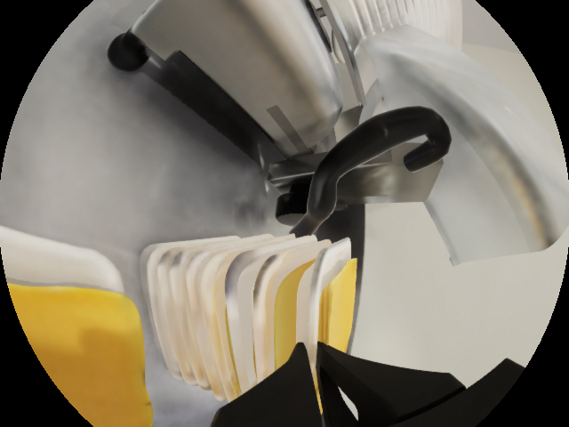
(1) I want to know how far pixel (x=269, y=52) is from the camera.
Solution: 11 centimeters
(2) I want to know how far pixel (x=322, y=67) is from the camera.
Solution: 14 centimeters
(3) I want to know how far pixel (x=349, y=24) is from the camera.
Solution: 14 centimeters
(4) I want to know how far pixel (x=301, y=283) is from the camera.
Solution: 9 centimeters
(5) I want to know how far pixel (x=444, y=176) is from the camera.
Solution: 20 centimeters
(6) I want to know how far pixel (x=206, y=349) is from the camera.
Solution: 10 centimeters
(7) What depth does the camera see pixel (x=440, y=116) at?
Solution: 11 centimeters
(8) Say how far pixel (x=322, y=67) is from pixel (x=440, y=116).
Solution: 11 centimeters
